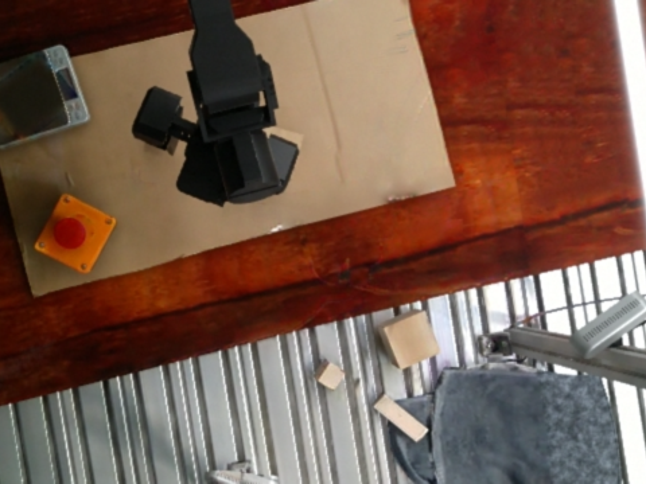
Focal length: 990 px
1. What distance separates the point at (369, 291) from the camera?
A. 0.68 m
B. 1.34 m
B. 1.34 m
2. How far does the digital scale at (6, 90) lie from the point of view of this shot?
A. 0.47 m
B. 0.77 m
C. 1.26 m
C. 1.26 m
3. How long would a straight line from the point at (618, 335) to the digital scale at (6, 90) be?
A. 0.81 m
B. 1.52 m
A. 0.81 m
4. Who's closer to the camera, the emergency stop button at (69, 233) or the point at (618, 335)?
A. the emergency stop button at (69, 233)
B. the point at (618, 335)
B. the point at (618, 335)
